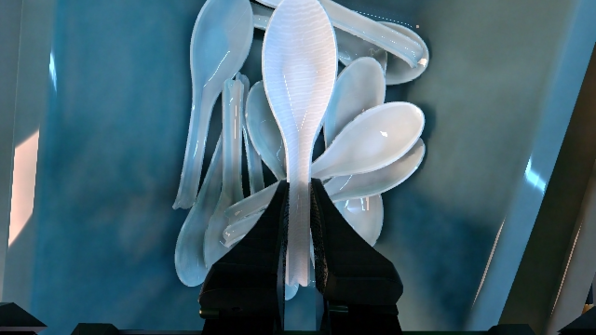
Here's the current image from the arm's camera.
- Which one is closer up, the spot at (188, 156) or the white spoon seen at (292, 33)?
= white spoon seen at (292, 33)
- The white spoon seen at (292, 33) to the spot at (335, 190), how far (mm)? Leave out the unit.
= 109
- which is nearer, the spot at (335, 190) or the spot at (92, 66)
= spot at (92, 66)
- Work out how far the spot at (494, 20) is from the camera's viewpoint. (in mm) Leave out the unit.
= 115
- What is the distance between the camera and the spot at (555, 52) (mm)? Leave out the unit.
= 89
